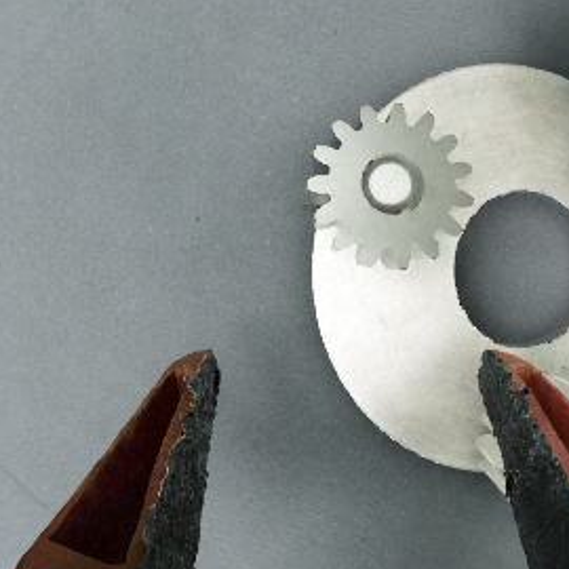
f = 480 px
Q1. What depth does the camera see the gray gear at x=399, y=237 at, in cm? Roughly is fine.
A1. approximately 11 centimetres

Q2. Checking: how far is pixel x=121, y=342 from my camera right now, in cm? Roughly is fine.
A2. approximately 15 centimetres

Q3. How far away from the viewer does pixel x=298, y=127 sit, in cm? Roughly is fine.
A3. approximately 15 centimetres

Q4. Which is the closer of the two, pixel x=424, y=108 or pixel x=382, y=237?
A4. pixel x=382, y=237

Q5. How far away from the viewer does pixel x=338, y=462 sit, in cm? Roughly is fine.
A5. approximately 15 centimetres

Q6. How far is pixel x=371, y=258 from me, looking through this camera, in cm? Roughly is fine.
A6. approximately 11 centimetres

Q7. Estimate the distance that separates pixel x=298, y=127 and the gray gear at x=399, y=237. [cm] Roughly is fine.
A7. approximately 6 centimetres

